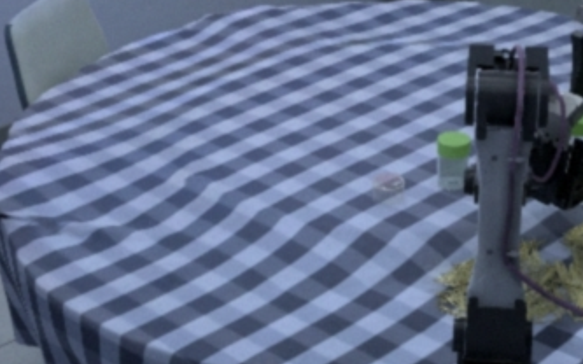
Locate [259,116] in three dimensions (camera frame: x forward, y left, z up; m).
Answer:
(2.162, 0.053, 0.111)

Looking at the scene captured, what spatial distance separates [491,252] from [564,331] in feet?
0.99

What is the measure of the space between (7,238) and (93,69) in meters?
0.64

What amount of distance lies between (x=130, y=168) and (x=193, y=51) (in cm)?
52.7

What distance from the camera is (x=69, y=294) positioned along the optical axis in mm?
1741

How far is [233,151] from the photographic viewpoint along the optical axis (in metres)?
2.05

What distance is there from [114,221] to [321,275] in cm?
35.1

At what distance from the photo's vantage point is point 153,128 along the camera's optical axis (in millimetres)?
2151

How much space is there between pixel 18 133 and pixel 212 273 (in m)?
0.57

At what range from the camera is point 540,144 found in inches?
68.65

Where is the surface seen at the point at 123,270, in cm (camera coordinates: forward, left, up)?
(179.6, 23.6, -12.4)

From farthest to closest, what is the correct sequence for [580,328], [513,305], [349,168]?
1. [349,168]
2. [580,328]
3. [513,305]

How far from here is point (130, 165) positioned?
6.681 ft

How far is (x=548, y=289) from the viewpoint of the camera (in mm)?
1711

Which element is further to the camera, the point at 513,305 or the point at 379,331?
the point at 379,331

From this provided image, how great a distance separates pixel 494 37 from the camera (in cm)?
253.6

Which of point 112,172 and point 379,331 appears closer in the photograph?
point 379,331

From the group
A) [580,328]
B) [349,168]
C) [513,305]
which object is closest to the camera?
[513,305]

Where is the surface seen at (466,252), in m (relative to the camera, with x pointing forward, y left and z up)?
(1.796, -0.249, -0.101)

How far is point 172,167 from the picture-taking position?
6.647 ft

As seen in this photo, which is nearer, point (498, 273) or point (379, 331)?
point (498, 273)

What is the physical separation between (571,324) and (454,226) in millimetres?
256

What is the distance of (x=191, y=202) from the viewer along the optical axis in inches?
76.08
